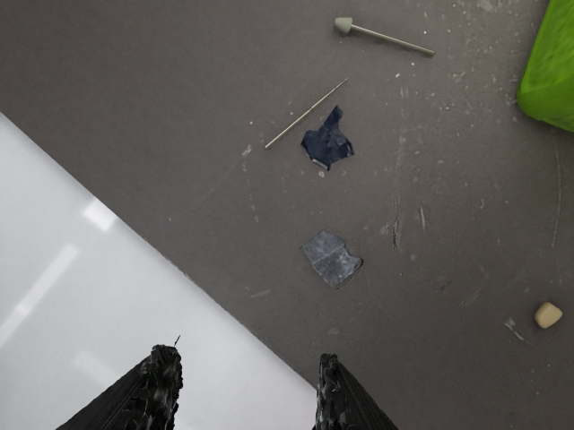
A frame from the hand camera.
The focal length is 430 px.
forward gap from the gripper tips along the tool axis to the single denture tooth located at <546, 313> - 8.6 cm
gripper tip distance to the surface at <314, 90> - 12.4 cm
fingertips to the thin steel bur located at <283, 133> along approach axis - 10.5 cm
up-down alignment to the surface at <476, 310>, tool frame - 4.9 cm down
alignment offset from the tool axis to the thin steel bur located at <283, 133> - 0.8 cm right, 3.0 cm up
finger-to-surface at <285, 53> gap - 13.2 cm
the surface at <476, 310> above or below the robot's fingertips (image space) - above
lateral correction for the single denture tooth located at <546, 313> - right
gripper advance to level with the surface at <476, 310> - 8.9 cm
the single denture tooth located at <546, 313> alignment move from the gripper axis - 12.8 cm right, 4.8 cm down
